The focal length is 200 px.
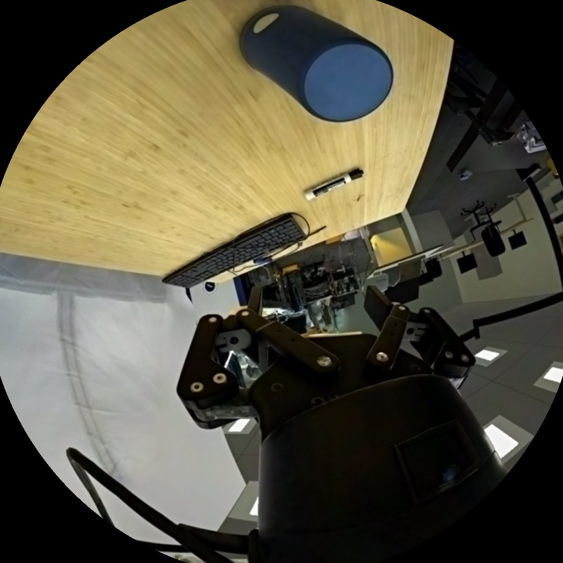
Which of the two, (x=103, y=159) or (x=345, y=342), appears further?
(x=103, y=159)

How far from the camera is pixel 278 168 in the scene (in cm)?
28.8

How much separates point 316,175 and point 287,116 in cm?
14.9

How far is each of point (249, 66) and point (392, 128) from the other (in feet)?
0.783

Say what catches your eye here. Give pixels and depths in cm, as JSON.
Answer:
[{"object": "black keyboard", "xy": [200, 269], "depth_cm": 56.1}, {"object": "dark blue cup", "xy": [347, 64], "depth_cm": 5.6}, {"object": "black marker", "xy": [342, 178], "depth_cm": 33.5}]

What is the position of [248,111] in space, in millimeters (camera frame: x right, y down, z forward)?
(-37, -191, 172)

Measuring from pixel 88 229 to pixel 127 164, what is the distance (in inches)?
6.56

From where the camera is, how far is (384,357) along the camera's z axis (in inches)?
2.93

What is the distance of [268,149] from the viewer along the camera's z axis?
0.794ft

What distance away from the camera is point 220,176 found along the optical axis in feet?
0.878

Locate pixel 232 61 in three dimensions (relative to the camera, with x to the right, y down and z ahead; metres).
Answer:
(-0.045, -0.203, 0.105)

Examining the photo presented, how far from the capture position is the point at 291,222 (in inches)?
17.47

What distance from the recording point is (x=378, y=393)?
0.125 feet

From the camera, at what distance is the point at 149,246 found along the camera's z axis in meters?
0.377

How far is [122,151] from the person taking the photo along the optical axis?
0.502 feet

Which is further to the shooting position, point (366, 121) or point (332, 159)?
point (332, 159)

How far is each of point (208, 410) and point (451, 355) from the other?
11.3cm

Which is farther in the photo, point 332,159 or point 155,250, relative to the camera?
point 155,250
